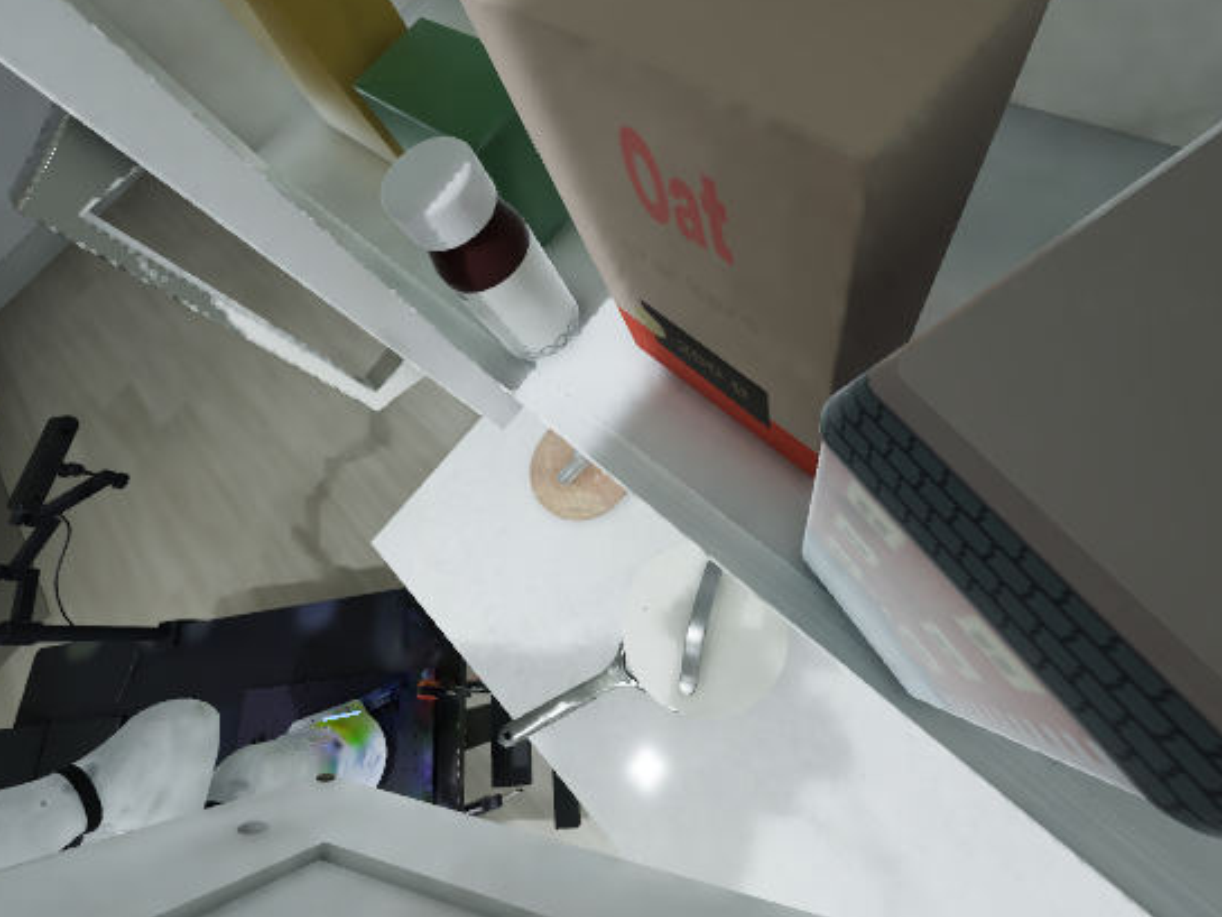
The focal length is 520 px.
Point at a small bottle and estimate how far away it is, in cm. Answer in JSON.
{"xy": [534, 292], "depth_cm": 25.7}
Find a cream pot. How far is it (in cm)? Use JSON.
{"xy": [622, 675], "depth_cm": 64.6}
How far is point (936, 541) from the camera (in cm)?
7.6
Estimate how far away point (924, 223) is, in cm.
11.6
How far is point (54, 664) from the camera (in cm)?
127.1
